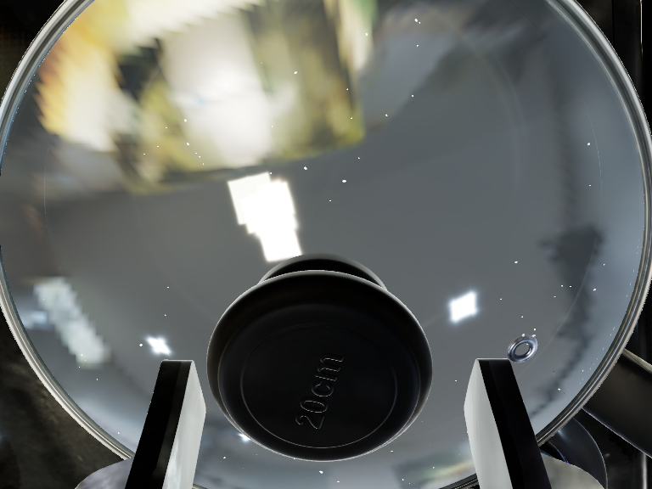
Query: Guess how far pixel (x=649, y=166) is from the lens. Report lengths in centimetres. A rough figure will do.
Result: Approx. 15 centimetres.
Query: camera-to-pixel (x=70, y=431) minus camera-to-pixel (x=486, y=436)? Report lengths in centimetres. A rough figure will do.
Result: Approx. 22 centimetres.
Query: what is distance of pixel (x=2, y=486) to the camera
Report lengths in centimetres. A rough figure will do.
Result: Approx. 36 centimetres.
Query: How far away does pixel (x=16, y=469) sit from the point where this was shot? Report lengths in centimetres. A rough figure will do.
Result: Approx. 35 centimetres.
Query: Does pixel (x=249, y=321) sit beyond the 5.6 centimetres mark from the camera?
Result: Yep.
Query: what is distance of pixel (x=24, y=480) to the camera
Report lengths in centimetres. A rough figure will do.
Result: Approx. 35 centimetres.
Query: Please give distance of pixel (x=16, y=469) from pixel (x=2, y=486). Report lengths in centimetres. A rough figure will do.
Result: Approx. 2 centimetres.
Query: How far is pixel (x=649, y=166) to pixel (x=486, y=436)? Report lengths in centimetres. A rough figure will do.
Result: Approx. 9 centimetres.
